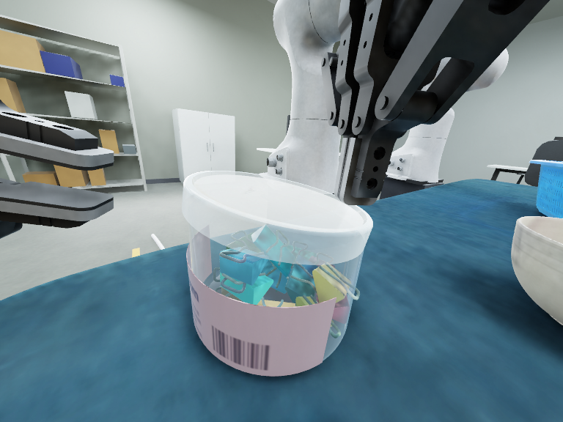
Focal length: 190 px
So how far away from us is the round plastic container at (261, 309) in this picture?
Answer:
Roughly 7.4 centimeters
closest to cam between the spot at (482, 379) and the spot at (144, 276)?
Answer:
The spot at (482, 379)
Pick the farther one: the spot at (139, 394) or the spot at (316, 74).
Answer:
The spot at (316, 74)
What depth would a depth sensor at the camera report for the spot at (325, 359)?
Answer:
Roughly 10.0 centimeters
